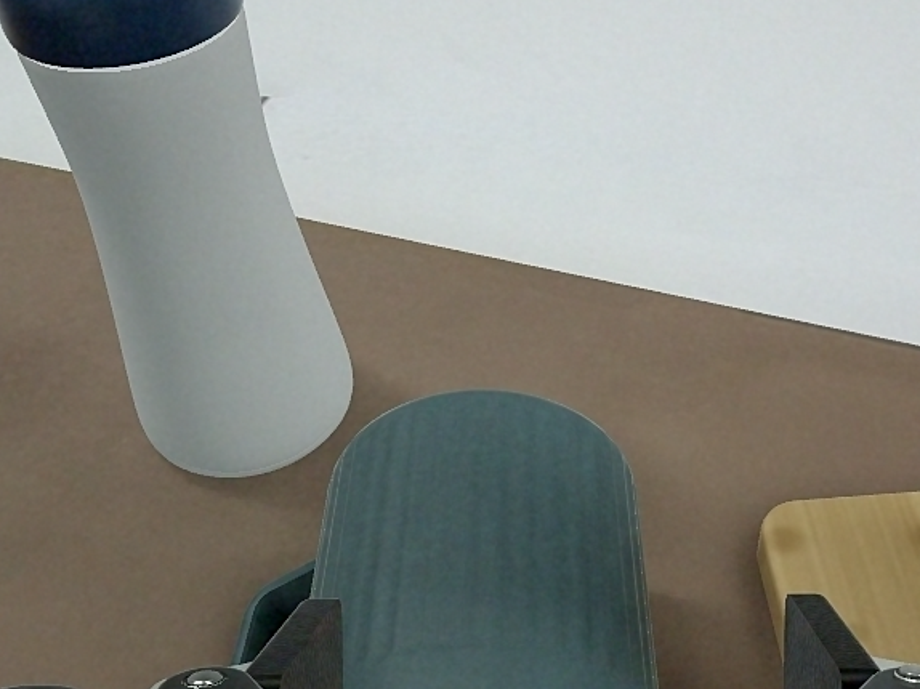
whats the distance gripper tips -> the white bottle at (228,273)
Report lengths in mm.
Answer: 159 millimeters
whats the distance gripper tips -> the point at (468,535)
Report lengths in mm.
Answer: 46 millimeters
whats the distance gripper tips -> the point at (266,548)
Report lengths in mm.
Answer: 164 millimeters
